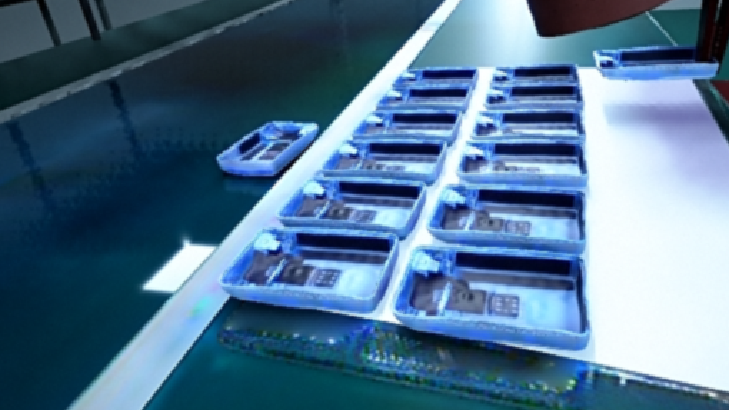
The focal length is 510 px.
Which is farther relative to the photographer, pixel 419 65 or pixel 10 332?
pixel 419 65

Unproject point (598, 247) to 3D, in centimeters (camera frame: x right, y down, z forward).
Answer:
(14.8, 2.7, 31.9)

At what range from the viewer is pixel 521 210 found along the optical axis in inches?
14.23

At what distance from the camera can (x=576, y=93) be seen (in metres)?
0.547

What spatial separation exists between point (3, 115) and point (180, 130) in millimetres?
329

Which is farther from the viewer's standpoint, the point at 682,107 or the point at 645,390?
the point at 682,107

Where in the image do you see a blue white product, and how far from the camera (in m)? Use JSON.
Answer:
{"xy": [486, 305], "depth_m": 0.283}

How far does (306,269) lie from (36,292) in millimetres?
195

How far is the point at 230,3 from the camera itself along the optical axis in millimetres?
1657

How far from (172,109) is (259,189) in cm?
32.2

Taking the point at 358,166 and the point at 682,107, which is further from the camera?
the point at 682,107

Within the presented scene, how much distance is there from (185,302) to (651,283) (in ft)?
0.913

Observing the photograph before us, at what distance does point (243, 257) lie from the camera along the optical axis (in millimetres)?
333

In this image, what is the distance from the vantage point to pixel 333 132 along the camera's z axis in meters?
0.552

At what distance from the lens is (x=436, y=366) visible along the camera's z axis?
25.6 cm

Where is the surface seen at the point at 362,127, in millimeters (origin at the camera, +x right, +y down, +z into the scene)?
(-2, -79, 517)

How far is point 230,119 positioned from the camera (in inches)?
25.45

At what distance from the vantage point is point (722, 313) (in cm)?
25.9
